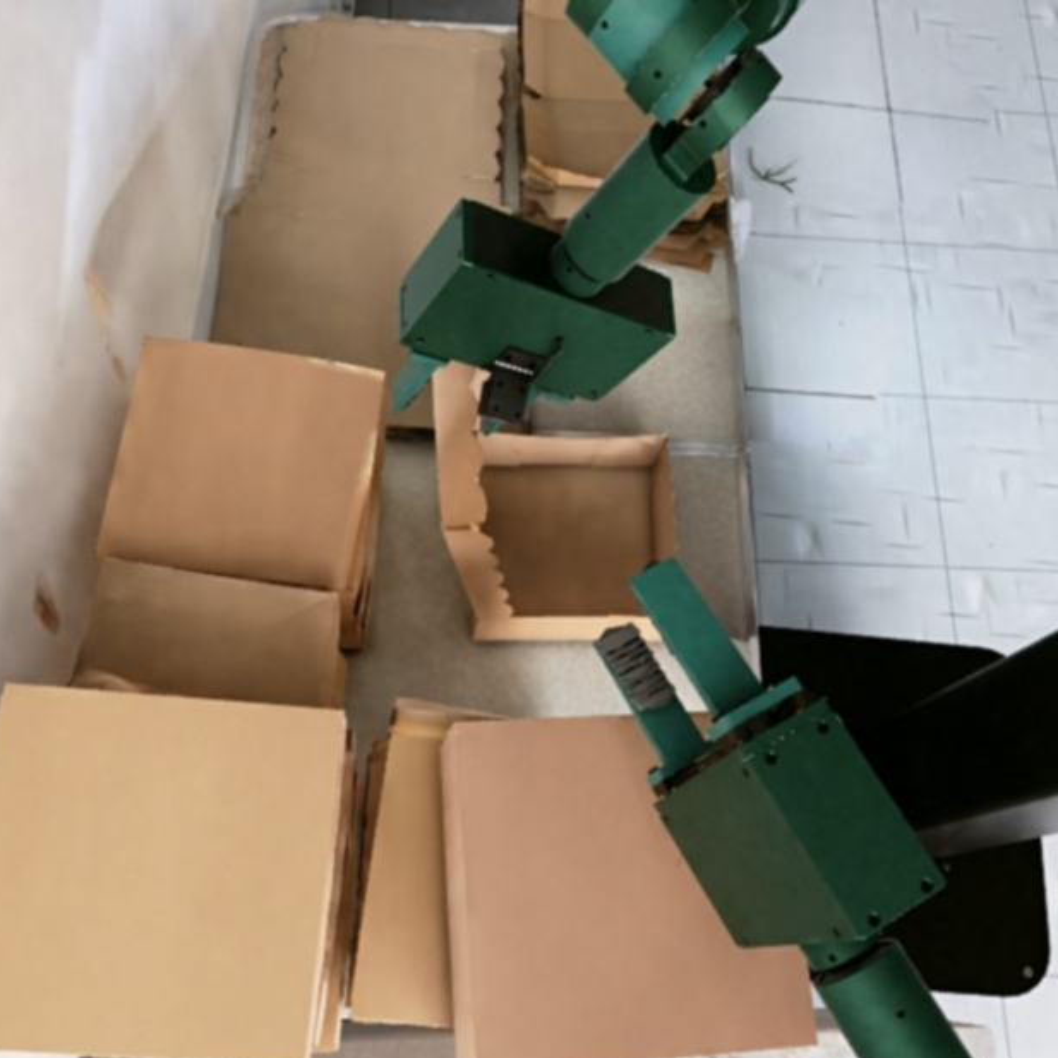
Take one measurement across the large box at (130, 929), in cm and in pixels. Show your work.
True span ≈ 20.4 cm
Edges: (120, 1057), (149, 694)
Span in the image = √((149 - 120)² + (1057 - 694)²) = 364 px
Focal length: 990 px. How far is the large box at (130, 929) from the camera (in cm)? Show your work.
Depth = focal length · true span / span in the image = 990 · 20.4 / 364 = 55.5 cm
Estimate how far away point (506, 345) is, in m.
0.616
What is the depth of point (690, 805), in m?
0.485
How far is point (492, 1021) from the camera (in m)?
0.558
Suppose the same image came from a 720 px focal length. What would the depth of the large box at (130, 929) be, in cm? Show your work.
Depth = focal length · true span / span in the image = 720 · 20.4 / 364 = 40.4 cm
